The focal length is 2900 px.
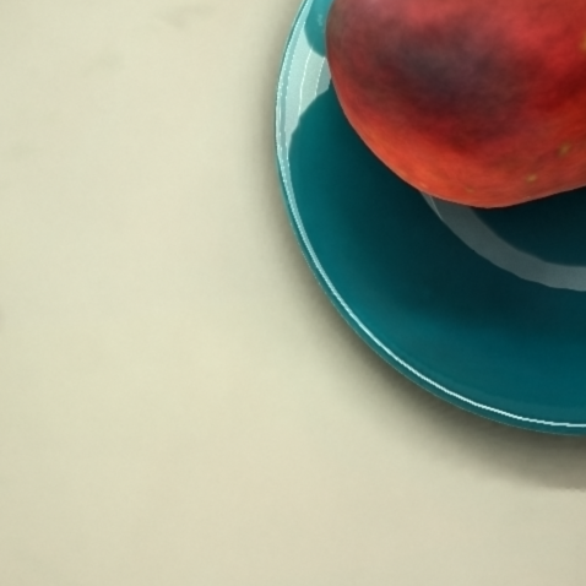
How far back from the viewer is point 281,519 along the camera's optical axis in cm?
44.8

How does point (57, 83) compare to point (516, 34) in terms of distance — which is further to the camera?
point (57, 83)

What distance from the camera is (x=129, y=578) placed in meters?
0.45

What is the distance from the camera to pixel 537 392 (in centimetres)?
43.9

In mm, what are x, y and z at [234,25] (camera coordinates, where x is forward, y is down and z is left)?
(476, -44, 10)

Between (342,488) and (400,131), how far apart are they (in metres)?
0.06

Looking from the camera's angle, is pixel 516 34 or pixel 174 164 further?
pixel 174 164

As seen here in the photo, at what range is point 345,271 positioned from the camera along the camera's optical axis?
449 mm

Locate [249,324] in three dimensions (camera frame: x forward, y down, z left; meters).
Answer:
(0.459, 0.005, 0.007)

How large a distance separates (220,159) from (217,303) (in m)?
0.03

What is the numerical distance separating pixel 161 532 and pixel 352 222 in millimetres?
57

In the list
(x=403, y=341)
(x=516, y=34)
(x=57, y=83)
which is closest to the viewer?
(x=516, y=34)

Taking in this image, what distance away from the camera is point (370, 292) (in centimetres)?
44.8

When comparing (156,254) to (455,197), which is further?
(156,254)

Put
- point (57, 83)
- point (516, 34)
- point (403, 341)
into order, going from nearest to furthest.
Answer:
point (516, 34), point (403, 341), point (57, 83)

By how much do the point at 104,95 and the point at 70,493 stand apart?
0.07 metres

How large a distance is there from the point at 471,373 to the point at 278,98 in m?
0.06

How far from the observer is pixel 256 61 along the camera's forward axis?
1.554 feet

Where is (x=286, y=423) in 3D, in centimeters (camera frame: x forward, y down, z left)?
(45.3, 2.0, 0.1)

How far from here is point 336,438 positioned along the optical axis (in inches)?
17.76

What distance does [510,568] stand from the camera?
0.44 metres

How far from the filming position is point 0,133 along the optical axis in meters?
0.47
